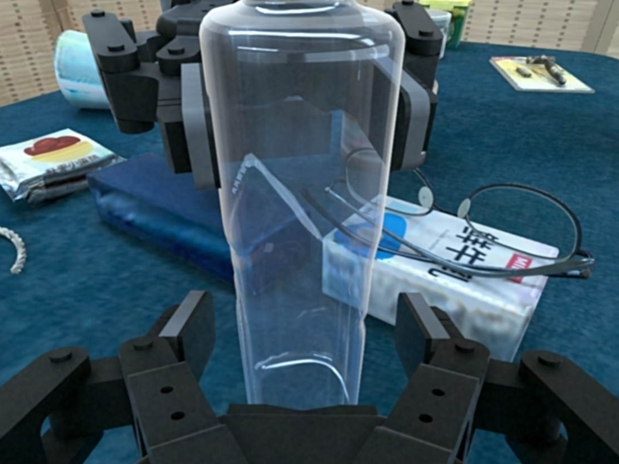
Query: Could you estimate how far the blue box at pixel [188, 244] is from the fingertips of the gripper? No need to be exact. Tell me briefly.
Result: That's about 5 in.
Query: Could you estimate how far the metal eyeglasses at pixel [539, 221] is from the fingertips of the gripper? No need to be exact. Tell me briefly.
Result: That's about 5 in.
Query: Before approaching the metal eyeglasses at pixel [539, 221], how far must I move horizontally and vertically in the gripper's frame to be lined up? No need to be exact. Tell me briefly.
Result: It's 4 in to the right and 1 in up.
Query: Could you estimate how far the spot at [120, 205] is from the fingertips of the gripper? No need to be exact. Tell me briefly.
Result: That's about 8 in.
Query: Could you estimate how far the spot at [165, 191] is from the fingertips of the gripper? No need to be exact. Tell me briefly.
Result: That's about 7 in.
